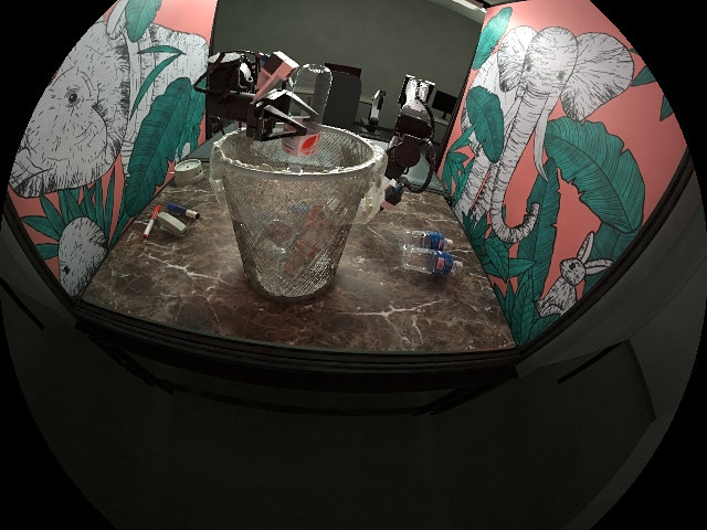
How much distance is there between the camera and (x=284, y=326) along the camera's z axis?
0.444 meters

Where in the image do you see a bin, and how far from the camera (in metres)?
(241,241), 0.385 metres

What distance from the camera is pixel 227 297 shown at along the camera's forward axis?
0.455m

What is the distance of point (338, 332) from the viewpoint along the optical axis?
46.0 cm

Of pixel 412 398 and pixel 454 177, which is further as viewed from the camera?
pixel 412 398

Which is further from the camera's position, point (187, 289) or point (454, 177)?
point (454, 177)

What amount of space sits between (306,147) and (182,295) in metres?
0.390

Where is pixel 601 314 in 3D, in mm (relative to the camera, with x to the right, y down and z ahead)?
(536, 106, 325)

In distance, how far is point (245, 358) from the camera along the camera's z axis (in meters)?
0.401

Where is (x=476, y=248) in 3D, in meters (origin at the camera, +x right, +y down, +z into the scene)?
(0.456, -0.059, 0.827)

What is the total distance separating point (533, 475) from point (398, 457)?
3.073ft

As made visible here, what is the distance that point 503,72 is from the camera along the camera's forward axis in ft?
1.932

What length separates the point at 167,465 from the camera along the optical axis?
1.921 ft

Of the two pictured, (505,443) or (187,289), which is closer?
(187,289)

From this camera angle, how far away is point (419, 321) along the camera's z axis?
515 millimetres

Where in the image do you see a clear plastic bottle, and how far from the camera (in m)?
[302, 107], 0.318 m

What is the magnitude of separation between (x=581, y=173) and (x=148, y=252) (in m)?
1.101

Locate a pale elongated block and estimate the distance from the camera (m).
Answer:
[179,231], 0.519 m

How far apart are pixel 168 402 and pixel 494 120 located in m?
1.844

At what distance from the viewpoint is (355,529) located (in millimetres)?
595
